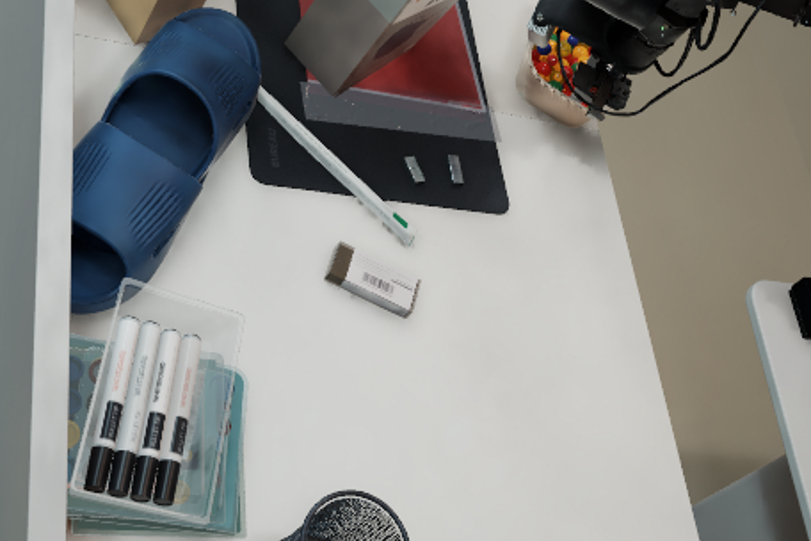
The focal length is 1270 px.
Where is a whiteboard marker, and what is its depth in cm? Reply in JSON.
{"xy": [189, 342], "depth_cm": 99.9}
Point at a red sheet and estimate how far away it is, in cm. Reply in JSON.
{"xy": [424, 72], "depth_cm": 138.8}
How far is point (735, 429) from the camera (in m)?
2.37
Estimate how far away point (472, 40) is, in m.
1.46
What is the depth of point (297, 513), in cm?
104.7
